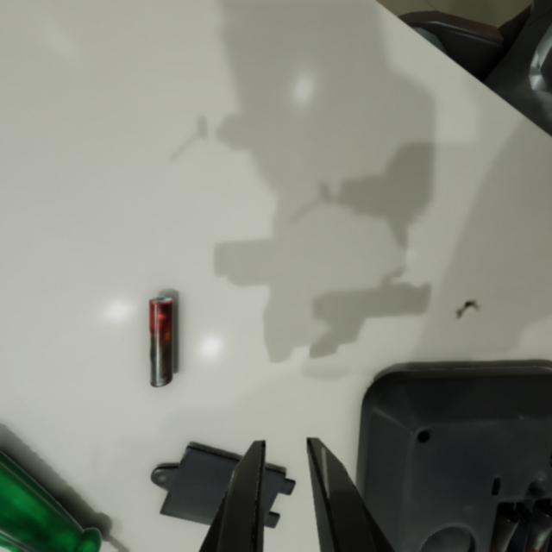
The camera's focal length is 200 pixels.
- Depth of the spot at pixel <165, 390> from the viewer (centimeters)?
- 11.0 cm
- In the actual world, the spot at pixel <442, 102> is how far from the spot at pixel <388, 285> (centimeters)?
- 9.7 cm
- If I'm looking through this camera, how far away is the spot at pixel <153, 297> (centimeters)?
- 10.3 cm
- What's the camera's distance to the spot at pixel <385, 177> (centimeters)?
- 10.6 cm
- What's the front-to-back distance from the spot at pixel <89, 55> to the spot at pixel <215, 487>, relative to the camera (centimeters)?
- 2.8 cm
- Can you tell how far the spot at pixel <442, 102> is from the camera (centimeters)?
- 10.4 cm
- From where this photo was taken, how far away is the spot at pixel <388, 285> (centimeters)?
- 11.3 cm
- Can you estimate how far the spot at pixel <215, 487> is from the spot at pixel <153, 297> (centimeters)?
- 11.5 cm
